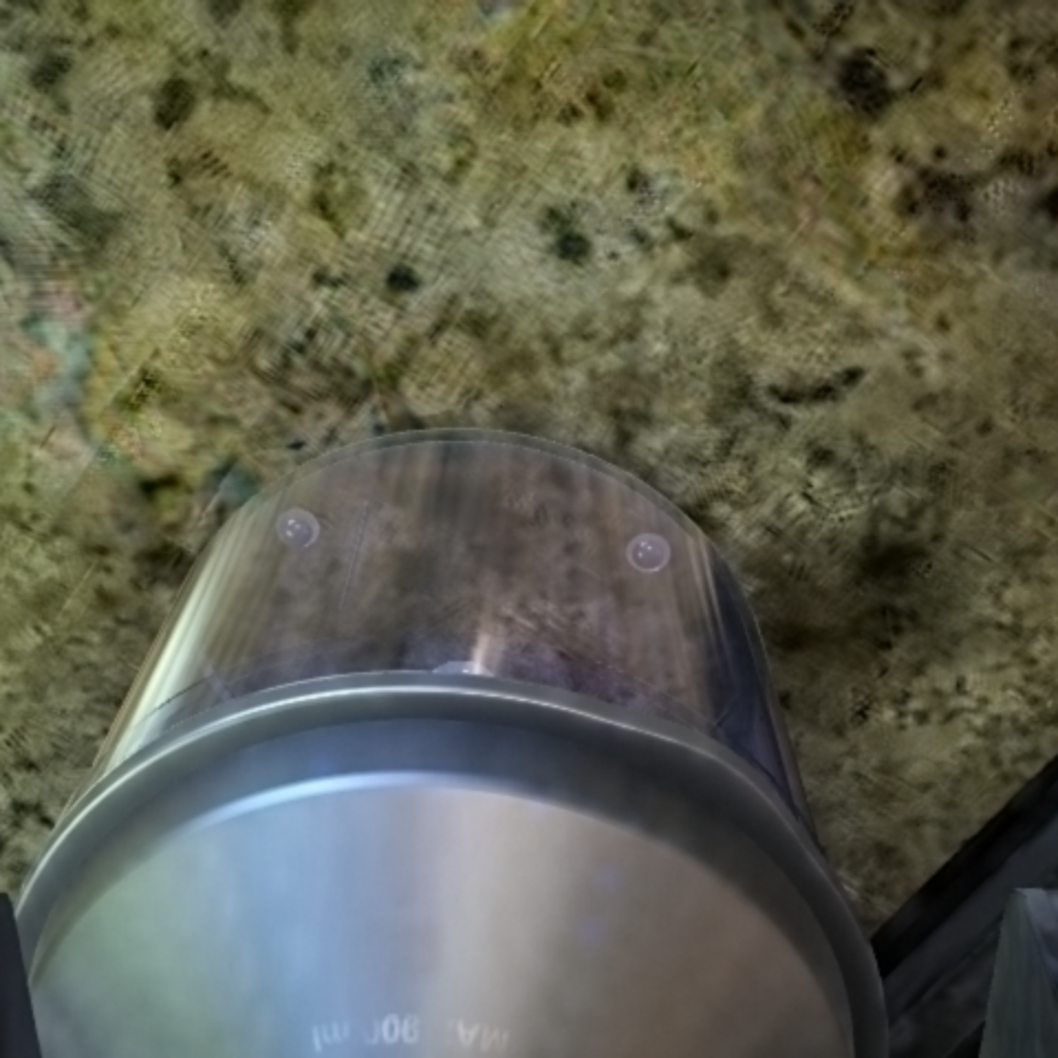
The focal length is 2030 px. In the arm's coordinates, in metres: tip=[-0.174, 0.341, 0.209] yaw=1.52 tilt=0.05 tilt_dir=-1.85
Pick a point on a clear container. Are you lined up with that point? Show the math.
Clear container: at (382, 543)
Where the gripper would land: (552, 97)
Offset right in the picture ~ -0.026 m
Offset up in the picture ~ -0.058 m
Picture right, in the arm's axes = (cos(yaw), sin(yaw)) = (cos(1.52), sin(1.52)) = (0.051, 0.999)
Picture up, in the arm's axes = (-sin(yaw), cos(yaw)) = (-0.999, 0.051)
Move = offset right * picture right + offset up * picture up = -0.026 * (0.051, 0.999) + (-0.058) * (-0.999, 0.051) = (0.057, -0.029) m
Goal = tip + move = (-0.174, 0.341) + (0.057, -0.029) = (-0.117, 0.312) m
Distance to move = sqrt(0.057**2 + (-0.029)**2) = 0.064 m
Lined up (within 0.02 m)? 0.064 >= 0.02, so no
